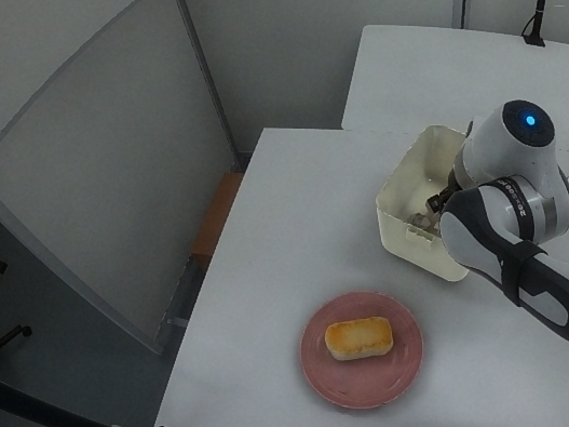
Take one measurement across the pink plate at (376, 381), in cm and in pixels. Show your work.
Physical size ≈ 20.1 cm
Opposite edges: (299, 349), (424, 349)
Apparent size = 424 − 299 = 125 px
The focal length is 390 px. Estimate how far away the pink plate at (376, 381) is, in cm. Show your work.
Distance = focal length × physical size ÷ apparent size = 390 × 20.1 ÷ 125 = 62.7 cm
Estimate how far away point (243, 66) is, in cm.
150.6
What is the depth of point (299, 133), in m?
0.952
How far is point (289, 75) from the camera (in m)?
1.505
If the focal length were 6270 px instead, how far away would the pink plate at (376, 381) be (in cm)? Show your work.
Distance = focal length × physical size ÷ apparent size = 6270 × 20.1 ÷ 125 = 1008.2 cm
